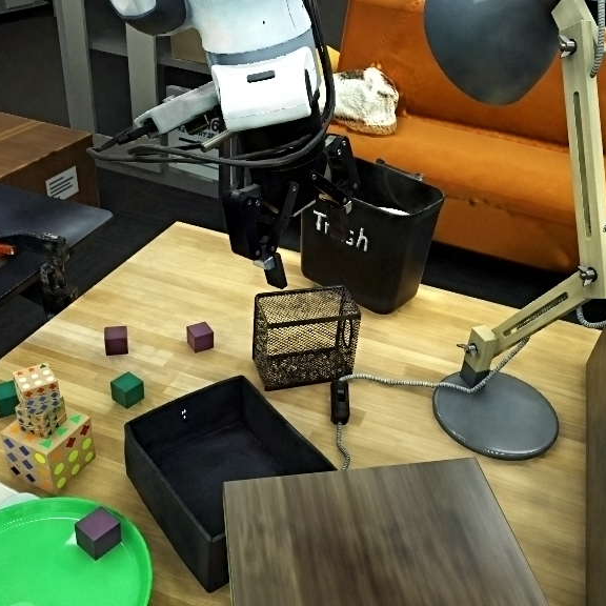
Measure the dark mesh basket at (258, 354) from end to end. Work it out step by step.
True span ≈ 12.9 cm
Edge pixels: (252, 343), (358, 332)
Apparent span = sqrt((358 - 252)^2 + (343 - 332)^2) = 107 px
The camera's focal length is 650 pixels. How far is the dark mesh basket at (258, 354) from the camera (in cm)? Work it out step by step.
Distance = focal length * true span / apparent span = 650 * 12.9 / 107 = 78.4 cm
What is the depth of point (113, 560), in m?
0.530
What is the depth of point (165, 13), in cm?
49.6
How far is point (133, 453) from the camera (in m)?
0.598
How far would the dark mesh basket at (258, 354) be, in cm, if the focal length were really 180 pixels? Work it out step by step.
Distance = focal length * true span / apparent span = 180 * 12.9 / 107 = 21.7 cm
